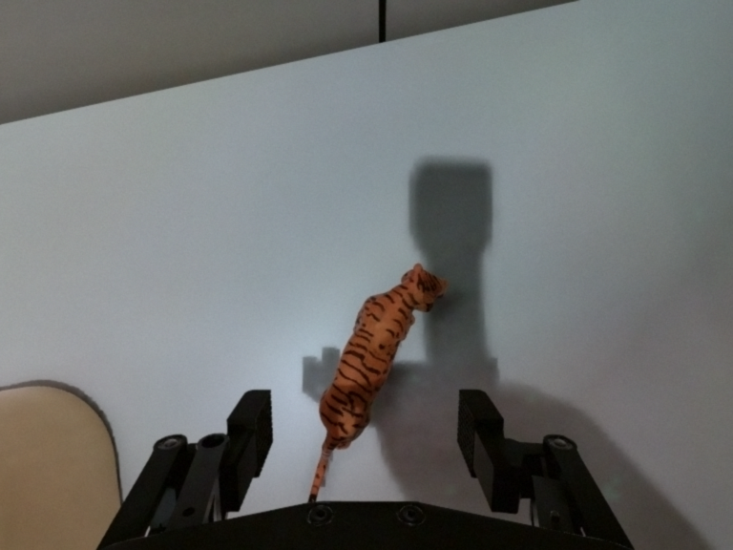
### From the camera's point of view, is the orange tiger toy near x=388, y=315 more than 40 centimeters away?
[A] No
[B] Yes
A

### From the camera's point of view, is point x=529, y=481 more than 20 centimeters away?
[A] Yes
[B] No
B

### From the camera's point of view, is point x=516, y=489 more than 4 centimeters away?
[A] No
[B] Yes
B

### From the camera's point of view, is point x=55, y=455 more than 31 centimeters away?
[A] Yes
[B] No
B

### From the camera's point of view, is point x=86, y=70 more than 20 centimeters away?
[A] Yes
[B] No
A

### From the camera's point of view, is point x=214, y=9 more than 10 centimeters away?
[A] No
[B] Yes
B

